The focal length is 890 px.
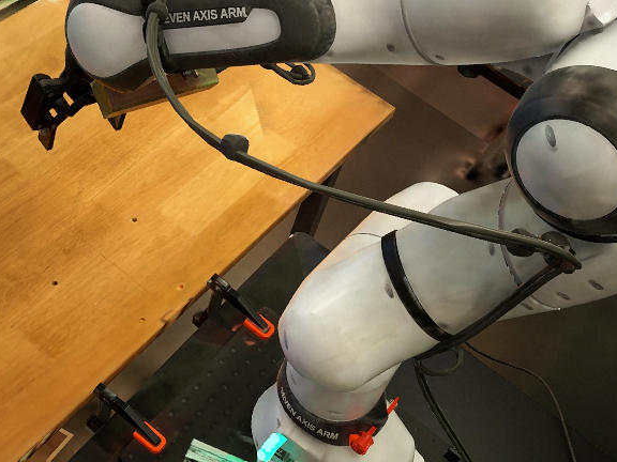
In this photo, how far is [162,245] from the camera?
1289 mm

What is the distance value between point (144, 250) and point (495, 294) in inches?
27.48

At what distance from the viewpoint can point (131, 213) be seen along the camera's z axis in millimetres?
1311

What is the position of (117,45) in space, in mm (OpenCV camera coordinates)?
(-152, -147, 697)

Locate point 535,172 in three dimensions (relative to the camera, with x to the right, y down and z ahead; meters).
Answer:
(0.136, -0.035, 0.541)

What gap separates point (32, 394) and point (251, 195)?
46.4 centimetres

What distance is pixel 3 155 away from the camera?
4.332ft

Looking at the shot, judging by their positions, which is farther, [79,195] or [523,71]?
[79,195]

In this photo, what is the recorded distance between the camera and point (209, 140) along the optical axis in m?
0.568

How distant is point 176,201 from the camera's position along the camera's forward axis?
1.345 metres

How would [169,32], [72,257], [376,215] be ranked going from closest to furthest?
[169,32] < [376,215] < [72,257]

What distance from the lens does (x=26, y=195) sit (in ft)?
4.220

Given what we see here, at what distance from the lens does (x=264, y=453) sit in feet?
3.442

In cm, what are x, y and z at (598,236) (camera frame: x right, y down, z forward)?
(18.9, 0.4, 58.8)

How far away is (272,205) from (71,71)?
0.535 meters

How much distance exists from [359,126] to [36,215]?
573 millimetres

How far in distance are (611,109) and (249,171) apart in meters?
0.949

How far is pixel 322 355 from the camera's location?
761 mm

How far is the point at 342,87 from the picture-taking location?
5.213ft

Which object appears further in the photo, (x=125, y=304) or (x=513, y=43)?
(x=125, y=304)

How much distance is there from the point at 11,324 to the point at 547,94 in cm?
85.0

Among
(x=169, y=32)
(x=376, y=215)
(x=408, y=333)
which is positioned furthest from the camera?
(x=376, y=215)

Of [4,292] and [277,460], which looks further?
[4,292]
